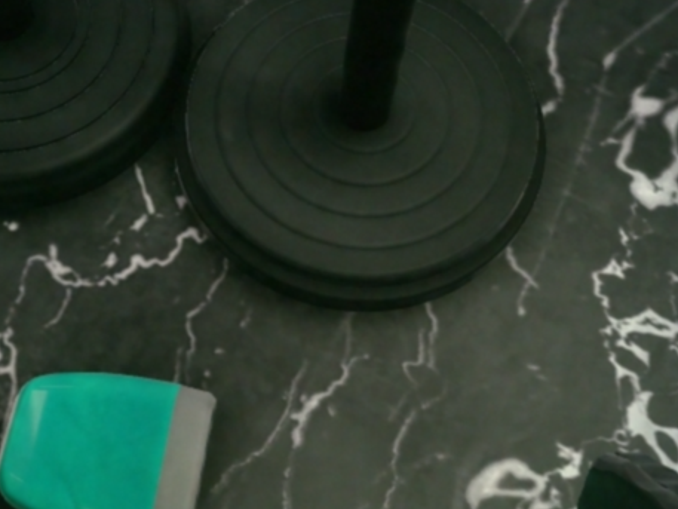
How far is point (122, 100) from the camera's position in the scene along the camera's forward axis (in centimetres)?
38.5

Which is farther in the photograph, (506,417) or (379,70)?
(506,417)

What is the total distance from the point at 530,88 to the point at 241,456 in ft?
0.463

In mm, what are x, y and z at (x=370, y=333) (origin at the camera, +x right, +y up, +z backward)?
(9, -23, -380)

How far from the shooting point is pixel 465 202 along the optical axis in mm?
377

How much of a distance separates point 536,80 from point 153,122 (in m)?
0.124

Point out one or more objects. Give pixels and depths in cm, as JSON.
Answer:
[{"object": "teal grey block", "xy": [144, 496], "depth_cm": 33.2}]

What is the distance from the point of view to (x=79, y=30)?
391 millimetres

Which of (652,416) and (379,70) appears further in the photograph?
(652,416)

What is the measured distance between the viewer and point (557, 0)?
43.3cm

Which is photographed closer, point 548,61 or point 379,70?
point 379,70

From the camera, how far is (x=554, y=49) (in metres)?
0.425

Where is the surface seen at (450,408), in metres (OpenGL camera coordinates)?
(0.032, -0.044, -0.372)

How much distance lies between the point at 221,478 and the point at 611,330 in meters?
0.123

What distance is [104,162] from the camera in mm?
383

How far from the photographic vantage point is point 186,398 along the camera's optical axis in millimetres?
344

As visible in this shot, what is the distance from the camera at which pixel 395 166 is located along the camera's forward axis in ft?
1.239

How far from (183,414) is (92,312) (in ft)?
0.171
